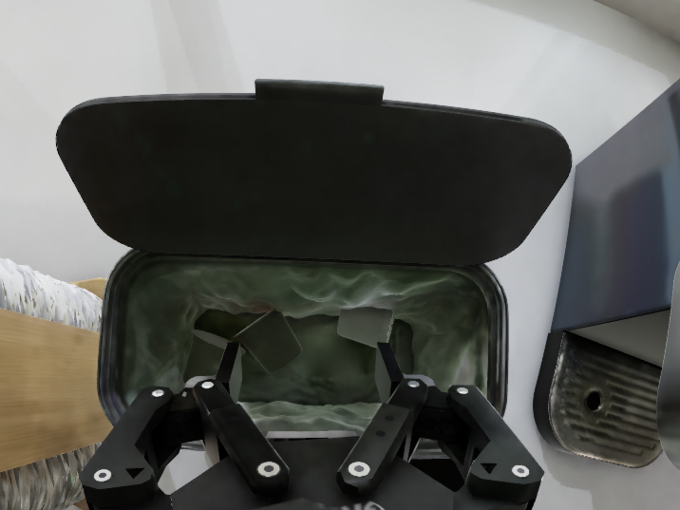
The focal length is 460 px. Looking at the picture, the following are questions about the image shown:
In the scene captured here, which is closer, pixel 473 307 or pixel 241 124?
pixel 241 124

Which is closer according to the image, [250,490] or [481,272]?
[250,490]

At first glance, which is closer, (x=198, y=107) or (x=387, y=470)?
(x=387, y=470)

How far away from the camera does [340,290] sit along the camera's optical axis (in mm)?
325

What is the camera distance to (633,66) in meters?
0.615

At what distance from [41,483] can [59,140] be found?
0.223 metres

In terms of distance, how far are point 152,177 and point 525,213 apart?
18.2 cm

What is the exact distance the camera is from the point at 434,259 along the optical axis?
0.262m

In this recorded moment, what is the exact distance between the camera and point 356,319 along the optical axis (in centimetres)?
38.5

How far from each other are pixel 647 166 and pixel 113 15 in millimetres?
692

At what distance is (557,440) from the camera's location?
1.402ft

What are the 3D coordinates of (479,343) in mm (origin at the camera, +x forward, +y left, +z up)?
(284, -89, -55)

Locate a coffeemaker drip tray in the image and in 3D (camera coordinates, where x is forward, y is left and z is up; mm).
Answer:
(618,415), at (435, -316, -172)

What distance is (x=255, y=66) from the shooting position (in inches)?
21.44

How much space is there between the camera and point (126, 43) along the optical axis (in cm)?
54.3

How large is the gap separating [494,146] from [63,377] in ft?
1.006

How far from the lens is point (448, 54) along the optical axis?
57.4cm

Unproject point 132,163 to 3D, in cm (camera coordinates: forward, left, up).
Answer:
(19.1, 9.2, 4.2)
